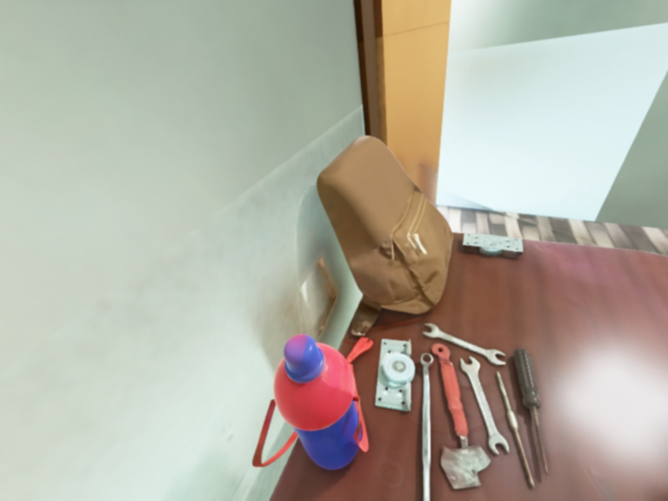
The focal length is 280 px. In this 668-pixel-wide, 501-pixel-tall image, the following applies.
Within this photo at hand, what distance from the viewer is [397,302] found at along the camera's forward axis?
50.0 cm

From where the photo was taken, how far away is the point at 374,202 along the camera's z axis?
46.6 cm

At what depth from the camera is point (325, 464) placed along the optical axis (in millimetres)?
326

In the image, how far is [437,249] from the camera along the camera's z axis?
550 millimetres

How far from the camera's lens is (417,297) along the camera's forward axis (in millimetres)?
495

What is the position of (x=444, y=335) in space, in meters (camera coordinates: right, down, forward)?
(0.190, 0.145, 0.474)

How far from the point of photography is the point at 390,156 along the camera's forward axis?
567 mm

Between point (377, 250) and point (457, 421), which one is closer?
point (457, 421)

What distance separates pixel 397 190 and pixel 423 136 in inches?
19.17

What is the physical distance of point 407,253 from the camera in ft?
1.610

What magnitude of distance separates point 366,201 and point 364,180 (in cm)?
4.3

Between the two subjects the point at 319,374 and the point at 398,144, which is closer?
the point at 319,374

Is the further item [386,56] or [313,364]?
[386,56]

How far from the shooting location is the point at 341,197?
43.5cm

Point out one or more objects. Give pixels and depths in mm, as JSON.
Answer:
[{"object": "brown cloth bag", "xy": [363, 203], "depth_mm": 444}, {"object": "grey handled screwdriver", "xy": [530, 398], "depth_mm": 365}, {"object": "silver plate", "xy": [401, 367], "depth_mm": 427}, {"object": "blue bottle", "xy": [319, 447], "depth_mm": 296}, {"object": "silver open-end wrench", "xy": [496, 438], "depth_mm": 349}]

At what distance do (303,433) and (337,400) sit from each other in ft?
0.199

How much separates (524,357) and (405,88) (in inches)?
27.31

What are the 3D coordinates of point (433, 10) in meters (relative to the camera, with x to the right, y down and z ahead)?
(0.265, -0.641, 0.737)
